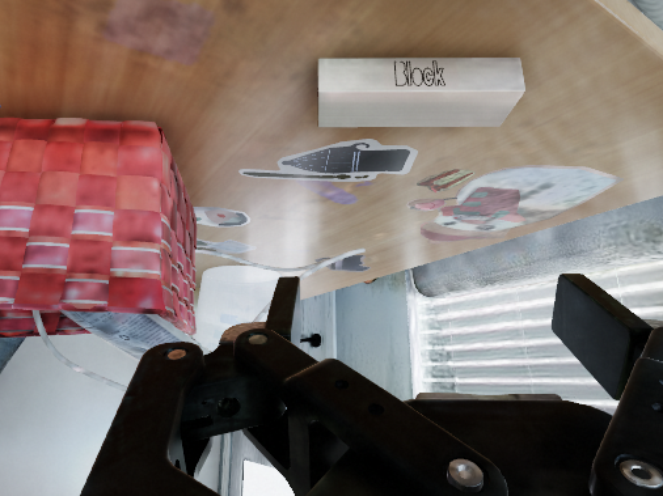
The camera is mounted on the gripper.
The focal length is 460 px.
* **the block at 355,101 width, estimated (centimetres):** 2.7
* **which farther the red basket at 46,200 or the white cable at 302,268:** white cable
* **longest extent of the block at 355,101 (centimetres):** 7.5
* **range to the block at 355,101 (centimetres):** 17.0
